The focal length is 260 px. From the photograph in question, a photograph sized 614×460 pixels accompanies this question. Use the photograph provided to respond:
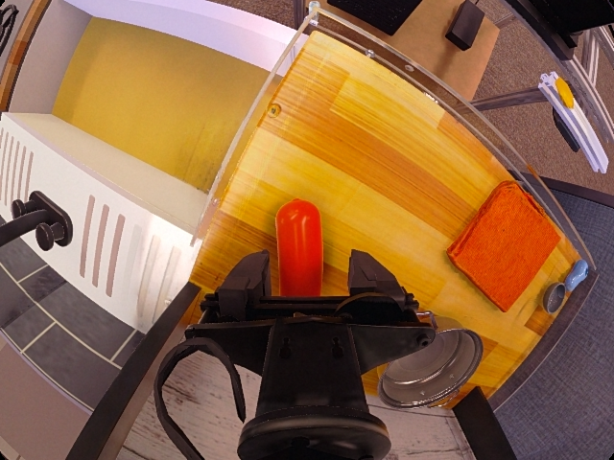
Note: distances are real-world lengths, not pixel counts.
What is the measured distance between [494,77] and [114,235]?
100.2 cm

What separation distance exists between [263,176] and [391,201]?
8.6cm

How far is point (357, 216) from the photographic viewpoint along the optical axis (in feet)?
0.558

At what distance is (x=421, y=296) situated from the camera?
18.9 cm

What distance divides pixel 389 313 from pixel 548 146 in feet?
3.570

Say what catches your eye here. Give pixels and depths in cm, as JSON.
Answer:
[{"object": "red sausage", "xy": [305, 281], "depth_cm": 15.1}, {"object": "grey scoop", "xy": [556, 289], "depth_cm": 19.2}]

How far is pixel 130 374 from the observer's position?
0.311ft

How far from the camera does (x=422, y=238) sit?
0.575 feet

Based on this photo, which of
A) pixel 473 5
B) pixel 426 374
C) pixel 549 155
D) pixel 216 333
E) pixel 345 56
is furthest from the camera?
pixel 549 155

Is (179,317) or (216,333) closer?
(216,333)

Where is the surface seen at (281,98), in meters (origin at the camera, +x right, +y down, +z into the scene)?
(-0.016, -0.082, 0.148)

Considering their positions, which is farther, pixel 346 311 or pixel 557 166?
pixel 557 166

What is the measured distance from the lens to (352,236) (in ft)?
0.571

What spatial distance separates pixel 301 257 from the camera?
147 mm

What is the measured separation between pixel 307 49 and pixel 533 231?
22.8 cm

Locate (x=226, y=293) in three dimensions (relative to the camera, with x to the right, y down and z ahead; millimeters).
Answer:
(-33, 26, 102)

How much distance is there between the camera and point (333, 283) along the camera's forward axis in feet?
0.602

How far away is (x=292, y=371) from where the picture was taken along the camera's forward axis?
0.067 m
